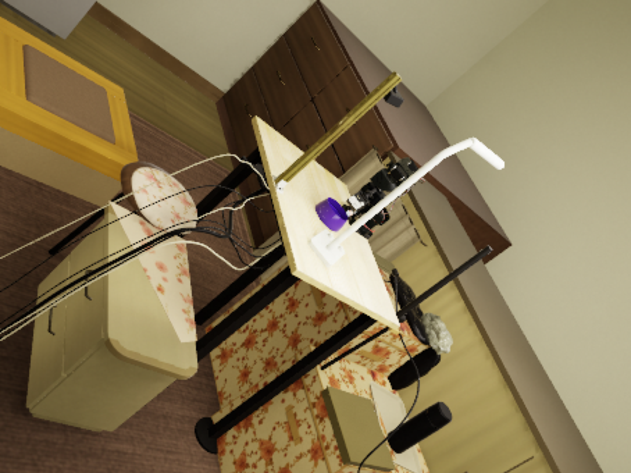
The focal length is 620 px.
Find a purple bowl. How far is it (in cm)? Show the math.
Position in the image: (328, 206)
Opposite edges: (319, 202), (343, 225)
Apparent span = √((343 - 319)² + (225 - 202)²) = 33 px
Physical span ≈ 8.7 cm
Distance = focal length × physical span / apparent span = 620 × 8.7 / 33 = 163.5 cm
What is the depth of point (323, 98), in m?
2.93
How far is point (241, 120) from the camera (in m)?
3.31
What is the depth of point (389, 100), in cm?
143.5
